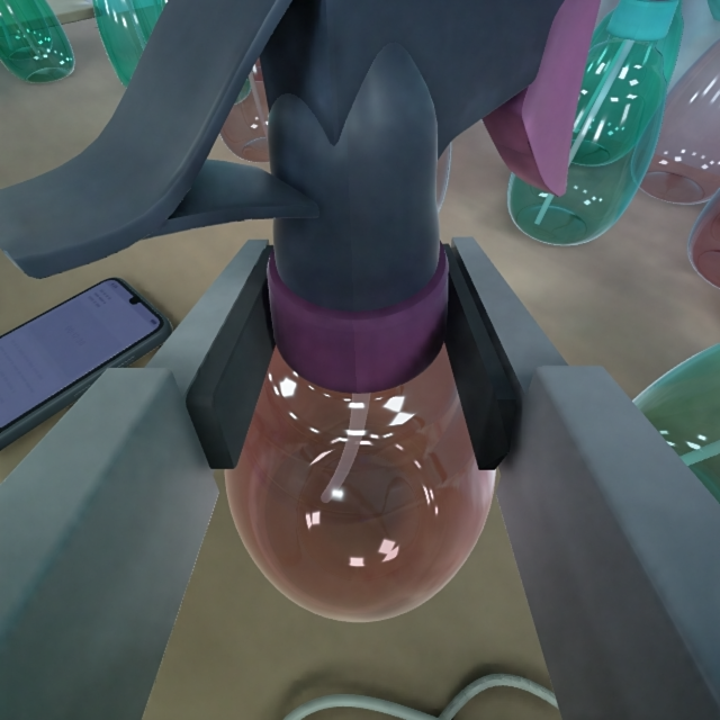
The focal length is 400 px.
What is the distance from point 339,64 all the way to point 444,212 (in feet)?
1.082

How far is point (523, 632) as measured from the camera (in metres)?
0.163

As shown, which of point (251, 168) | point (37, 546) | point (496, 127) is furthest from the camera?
point (496, 127)

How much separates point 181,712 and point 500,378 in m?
0.187

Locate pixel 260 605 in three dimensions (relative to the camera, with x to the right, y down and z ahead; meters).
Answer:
(-0.042, 0.105, 0.170)

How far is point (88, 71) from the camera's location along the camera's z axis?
1.801 ft

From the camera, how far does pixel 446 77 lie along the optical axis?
4.4 centimetres

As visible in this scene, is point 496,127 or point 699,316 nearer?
point 496,127

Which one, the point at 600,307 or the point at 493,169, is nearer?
the point at 600,307

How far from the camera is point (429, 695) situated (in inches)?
5.96

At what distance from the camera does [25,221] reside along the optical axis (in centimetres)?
2.9

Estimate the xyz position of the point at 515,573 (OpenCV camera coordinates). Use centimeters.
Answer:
(6.9, 9.4, 17.6)

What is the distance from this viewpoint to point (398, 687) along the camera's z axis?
0.153m

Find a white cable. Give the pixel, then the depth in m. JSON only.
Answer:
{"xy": [348, 702], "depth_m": 0.142}

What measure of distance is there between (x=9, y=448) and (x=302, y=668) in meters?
0.191

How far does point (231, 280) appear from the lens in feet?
0.211

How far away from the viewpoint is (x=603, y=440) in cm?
3.1

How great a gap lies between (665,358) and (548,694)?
198 mm
